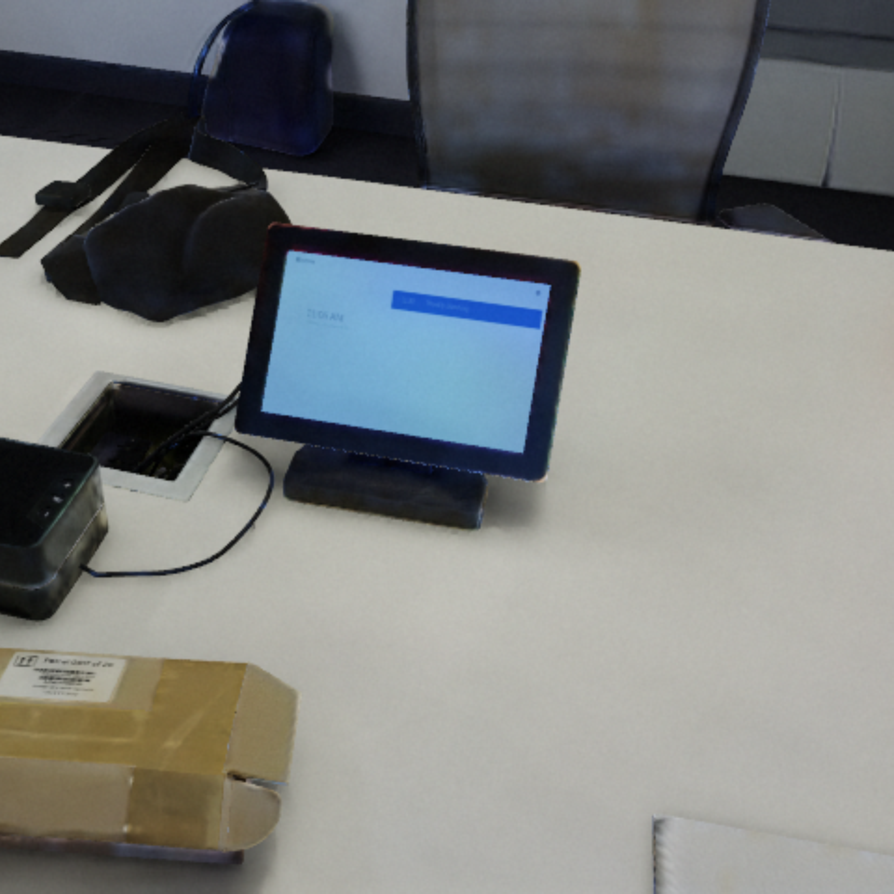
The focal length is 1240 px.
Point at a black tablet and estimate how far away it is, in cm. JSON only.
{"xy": [414, 433], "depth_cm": 100.0}
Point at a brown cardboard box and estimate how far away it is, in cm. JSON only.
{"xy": [19, 740], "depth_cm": 74.1}
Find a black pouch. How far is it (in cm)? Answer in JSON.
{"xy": [211, 256], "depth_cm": 129.2}
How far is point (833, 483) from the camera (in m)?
1.07
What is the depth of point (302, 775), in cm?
80.9
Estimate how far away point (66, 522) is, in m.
0.92
